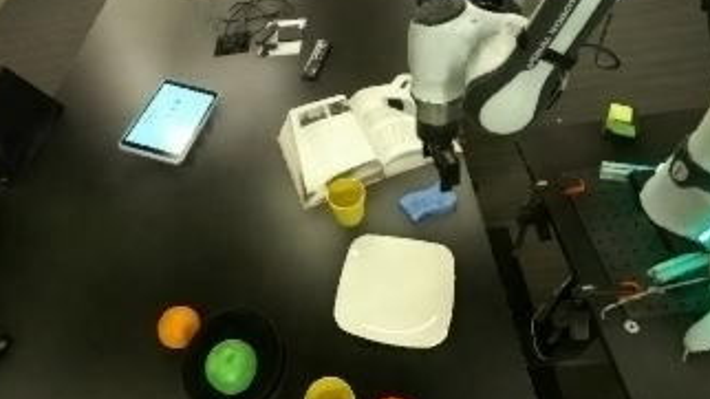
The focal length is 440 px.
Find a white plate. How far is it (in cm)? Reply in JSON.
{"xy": [417, 289], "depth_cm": 82.4}
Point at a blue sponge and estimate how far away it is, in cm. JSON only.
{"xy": [424, 208], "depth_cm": 91.7}
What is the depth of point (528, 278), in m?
1.556
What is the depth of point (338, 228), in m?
0.942
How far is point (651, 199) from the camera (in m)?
0.766
